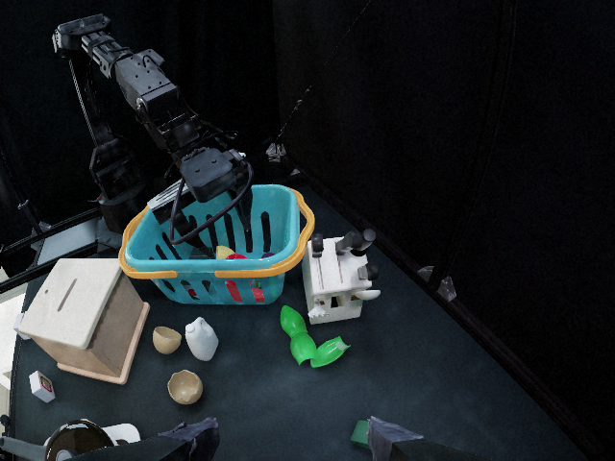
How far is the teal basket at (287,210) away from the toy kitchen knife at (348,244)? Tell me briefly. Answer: Estimated: 176mm.
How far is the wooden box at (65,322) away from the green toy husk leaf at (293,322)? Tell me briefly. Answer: Estimated: 315mm.
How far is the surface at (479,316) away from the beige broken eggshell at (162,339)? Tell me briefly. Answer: Estimated: 460mm.
